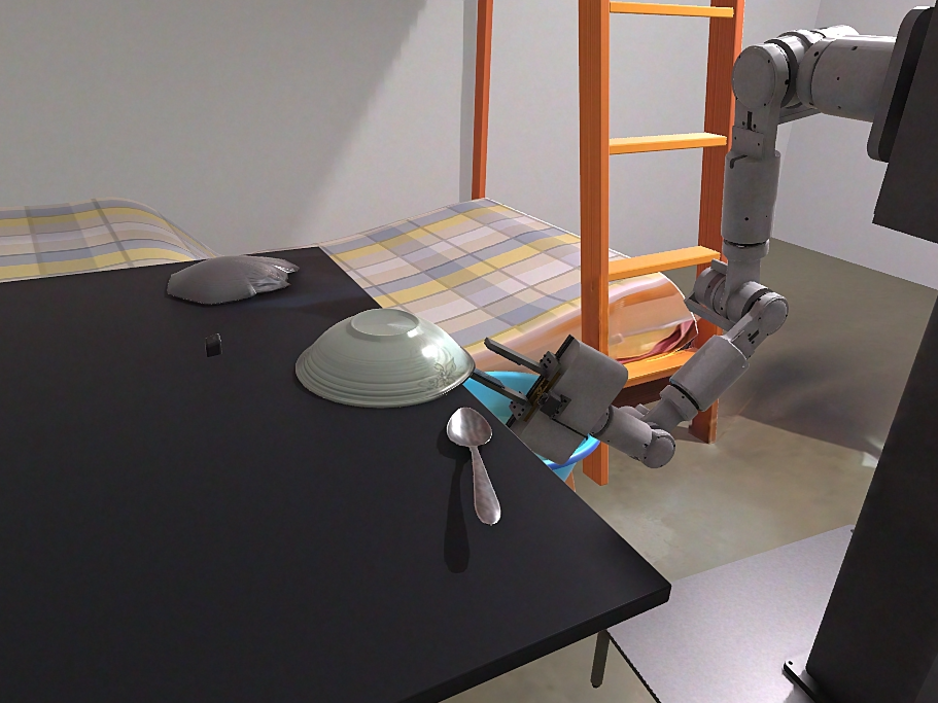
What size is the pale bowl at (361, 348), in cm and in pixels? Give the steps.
Actual size ≈ 20.8 cm
Edges: (297, 358), (473, 358)
Apparent size = 473 − 297 = 176 px
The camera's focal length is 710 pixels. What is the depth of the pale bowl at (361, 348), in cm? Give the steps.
Depth = focal length × actual size ÷ apparent size = 710 × 20.8 ÷ 176 = 83.9 cm
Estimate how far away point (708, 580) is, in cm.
116.9
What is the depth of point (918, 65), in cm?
70.7
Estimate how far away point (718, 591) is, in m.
1.147
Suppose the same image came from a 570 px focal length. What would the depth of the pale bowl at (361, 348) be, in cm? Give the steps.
Depth = focal length × actual size ÷ apparent size = 570 × 20.8 ÷ 176 = 67.4 cm
